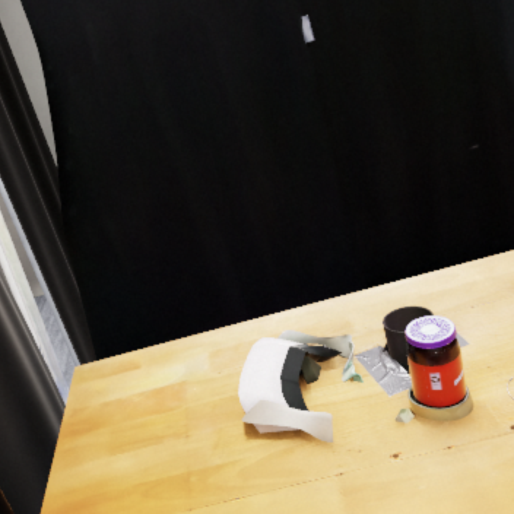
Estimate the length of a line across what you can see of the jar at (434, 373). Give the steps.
Actual size ≈ 7.1 cm
Edge pixels: (410, 377), (464, 369)
Size in pixels = √((464 - 410)² + (377 - 369)²) = 55 px
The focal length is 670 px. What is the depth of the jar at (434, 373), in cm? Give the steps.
Distance from the camera = focal length × actual size / size in pixels = 670 × 7.1 / 55 = 86.5 cm
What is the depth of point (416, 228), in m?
1.55
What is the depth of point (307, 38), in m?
1.28
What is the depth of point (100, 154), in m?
1.37
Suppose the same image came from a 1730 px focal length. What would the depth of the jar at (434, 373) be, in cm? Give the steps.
Distance from the camera = focal length × actual size / size in pixels = 1730 × 7.1 / 55 = 223.3 cm
